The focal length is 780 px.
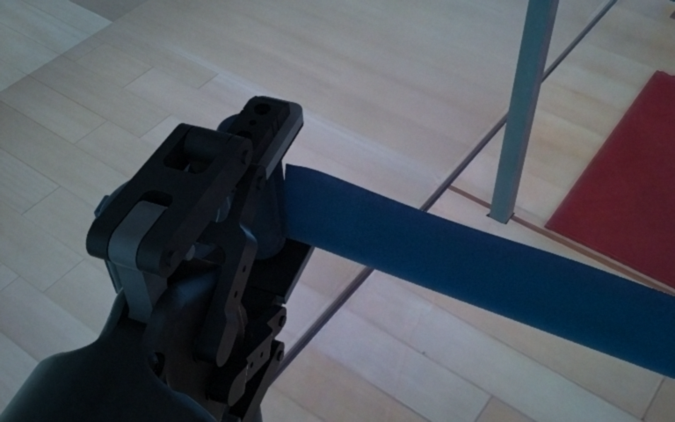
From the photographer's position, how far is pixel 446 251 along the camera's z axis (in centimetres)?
31.1

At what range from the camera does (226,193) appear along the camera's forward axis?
0.246 metres

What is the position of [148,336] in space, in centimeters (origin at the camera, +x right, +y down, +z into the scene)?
(-5.6, 3.7, 23.2)

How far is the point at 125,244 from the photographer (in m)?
0.218

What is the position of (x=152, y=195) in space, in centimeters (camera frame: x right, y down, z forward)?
(-5.6, -0.5, 23.4)

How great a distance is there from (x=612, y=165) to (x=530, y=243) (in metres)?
0.299

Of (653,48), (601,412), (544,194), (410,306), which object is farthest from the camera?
(653,48)

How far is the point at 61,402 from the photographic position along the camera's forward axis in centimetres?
21.9

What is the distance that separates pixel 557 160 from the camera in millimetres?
1680

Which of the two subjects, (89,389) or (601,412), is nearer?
(89,389)

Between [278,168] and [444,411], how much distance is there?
3.451 feet

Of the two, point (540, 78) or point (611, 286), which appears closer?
point (611, 286)

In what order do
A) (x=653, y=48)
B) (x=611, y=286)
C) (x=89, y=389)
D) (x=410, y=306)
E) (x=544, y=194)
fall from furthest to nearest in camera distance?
(x=653, y=48) > (x=544, y=194) > (x=410, y=306) > (x=611, y=286) > (x=89, y=389)

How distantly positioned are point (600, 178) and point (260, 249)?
142.8 cm

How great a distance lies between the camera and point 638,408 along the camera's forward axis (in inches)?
50.39

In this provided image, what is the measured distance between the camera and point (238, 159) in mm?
249

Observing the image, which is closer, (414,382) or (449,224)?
(449,224)

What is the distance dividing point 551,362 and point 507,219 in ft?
1.078

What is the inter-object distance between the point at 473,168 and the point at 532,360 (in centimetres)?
47.7

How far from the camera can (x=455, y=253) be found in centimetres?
31.0

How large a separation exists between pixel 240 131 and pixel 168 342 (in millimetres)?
83

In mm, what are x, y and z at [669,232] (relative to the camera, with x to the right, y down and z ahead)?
(653, 42, 1533)

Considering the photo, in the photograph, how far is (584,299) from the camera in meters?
0.304
